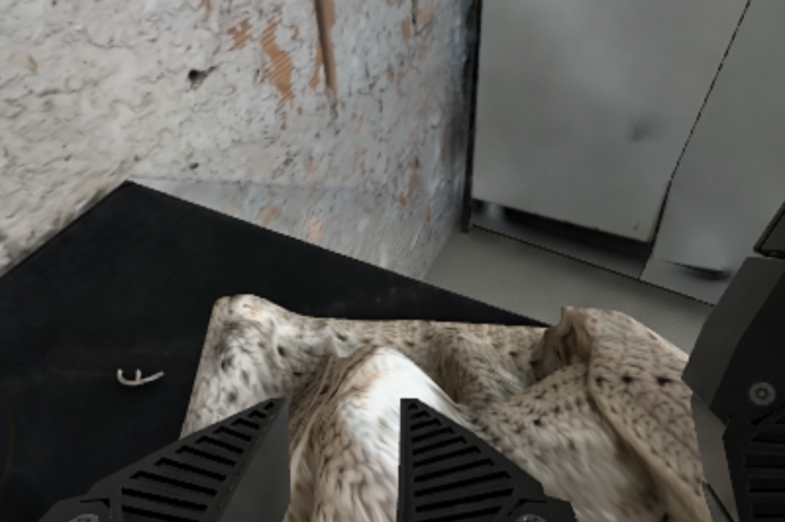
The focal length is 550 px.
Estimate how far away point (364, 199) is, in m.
0.897
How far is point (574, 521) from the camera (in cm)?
8.9
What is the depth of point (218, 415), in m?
0.249
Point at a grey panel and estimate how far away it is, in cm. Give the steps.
Location: (615, 97)
Edges: (477, 93), (692, 127)
Size in pixels = √((692 - 477)² + (127 - 93)²) = 218 px
Actual size ≈ 39.9 cm
Distance = focal length × actual size / size in pixels = 550 × 39.9 / 218 = 100.7 cm
